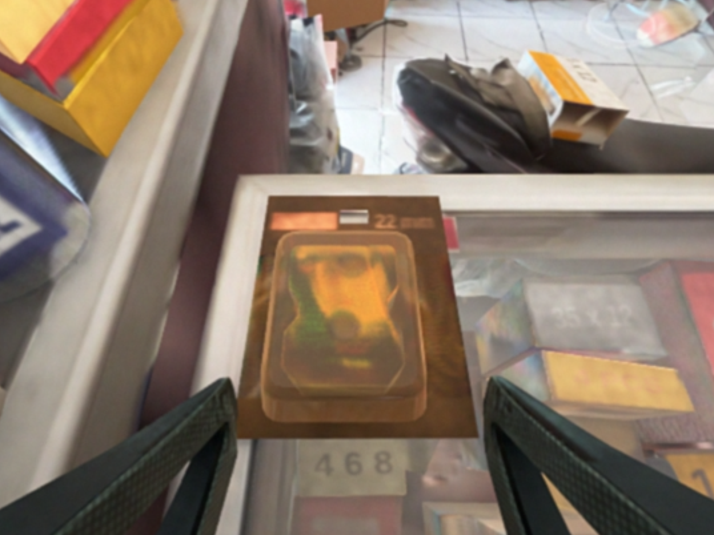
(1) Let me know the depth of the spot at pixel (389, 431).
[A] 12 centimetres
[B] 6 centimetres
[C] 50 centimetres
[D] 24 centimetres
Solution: [A]
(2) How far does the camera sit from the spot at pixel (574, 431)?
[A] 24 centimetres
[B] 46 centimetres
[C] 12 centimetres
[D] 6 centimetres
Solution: [D]
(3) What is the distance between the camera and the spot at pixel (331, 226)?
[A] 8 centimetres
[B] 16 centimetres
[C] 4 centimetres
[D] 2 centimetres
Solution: [B]
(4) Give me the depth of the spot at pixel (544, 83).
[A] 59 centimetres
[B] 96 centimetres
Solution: [A]
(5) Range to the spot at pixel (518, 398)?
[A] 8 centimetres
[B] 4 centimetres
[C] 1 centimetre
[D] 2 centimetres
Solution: [A]
